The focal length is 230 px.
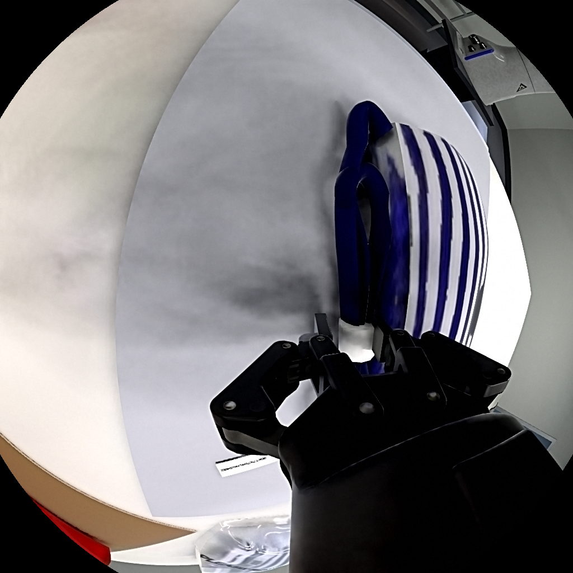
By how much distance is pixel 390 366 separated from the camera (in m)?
0.120

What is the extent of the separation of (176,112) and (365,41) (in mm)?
206

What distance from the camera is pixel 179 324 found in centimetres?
12.9

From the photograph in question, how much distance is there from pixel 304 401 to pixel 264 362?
0.375 ft

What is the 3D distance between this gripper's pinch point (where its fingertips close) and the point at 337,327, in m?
0.017

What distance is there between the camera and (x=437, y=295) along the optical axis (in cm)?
13.6

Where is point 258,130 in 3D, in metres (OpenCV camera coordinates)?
(-0.017, -0.097, 0.119)

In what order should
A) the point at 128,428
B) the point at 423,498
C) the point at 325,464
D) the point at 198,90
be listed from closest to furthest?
1. the point at 423,498
2. the point at 325,464
3. the point at 198,90
4. the point at 128,428

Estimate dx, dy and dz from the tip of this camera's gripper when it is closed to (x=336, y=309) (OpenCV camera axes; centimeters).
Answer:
(-0.5, -1.0, 1.1)

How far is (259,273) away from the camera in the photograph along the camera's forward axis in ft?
0.470

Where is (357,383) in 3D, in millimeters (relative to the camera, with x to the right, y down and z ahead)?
(26, 36, 77)

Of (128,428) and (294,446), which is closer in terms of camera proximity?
(294,446)

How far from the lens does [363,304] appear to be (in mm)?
147

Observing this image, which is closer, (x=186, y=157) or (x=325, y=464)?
(x=325, y=464)

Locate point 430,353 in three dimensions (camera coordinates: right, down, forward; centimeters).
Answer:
(8.1, 3.8, 10.8)

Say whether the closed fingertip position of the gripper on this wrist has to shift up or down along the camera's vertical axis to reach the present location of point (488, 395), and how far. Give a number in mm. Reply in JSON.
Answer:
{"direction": "down", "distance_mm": 20}

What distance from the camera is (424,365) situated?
80mm

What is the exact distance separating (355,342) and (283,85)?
0.185 metres

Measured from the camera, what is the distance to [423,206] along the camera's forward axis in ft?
0.402

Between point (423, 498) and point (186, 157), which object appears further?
point (186, 157)

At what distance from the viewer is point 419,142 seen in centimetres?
11.3

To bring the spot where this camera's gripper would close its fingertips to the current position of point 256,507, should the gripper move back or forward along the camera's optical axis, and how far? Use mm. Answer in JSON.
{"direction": "forward", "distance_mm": 53}

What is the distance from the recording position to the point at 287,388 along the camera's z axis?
115 mm

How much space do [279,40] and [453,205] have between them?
179mm

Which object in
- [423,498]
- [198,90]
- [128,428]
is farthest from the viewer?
[128,428]

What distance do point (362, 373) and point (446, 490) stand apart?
161 mm

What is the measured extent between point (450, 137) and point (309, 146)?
9.36 inches
